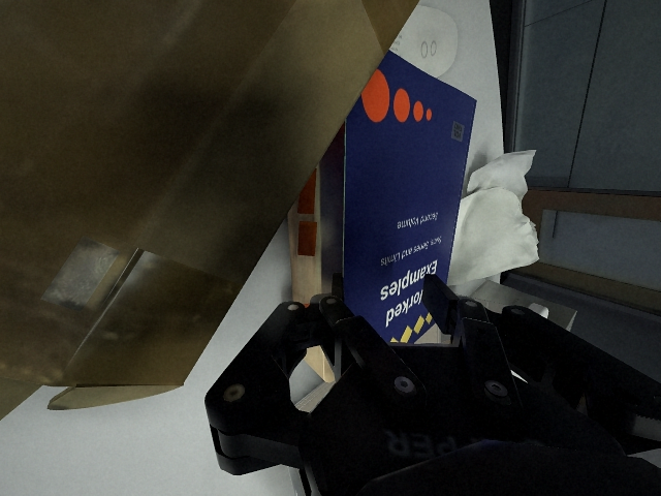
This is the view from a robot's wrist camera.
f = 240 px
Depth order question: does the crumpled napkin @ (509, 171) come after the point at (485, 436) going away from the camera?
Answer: Yes.
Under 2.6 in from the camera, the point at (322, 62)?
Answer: No.
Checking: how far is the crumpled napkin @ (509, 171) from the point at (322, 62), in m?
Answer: 0.313 m.
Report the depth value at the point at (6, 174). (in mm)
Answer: 68 mm.
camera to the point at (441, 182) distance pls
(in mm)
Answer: 213 mm.
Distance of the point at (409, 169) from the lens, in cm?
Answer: 17.5 cm.
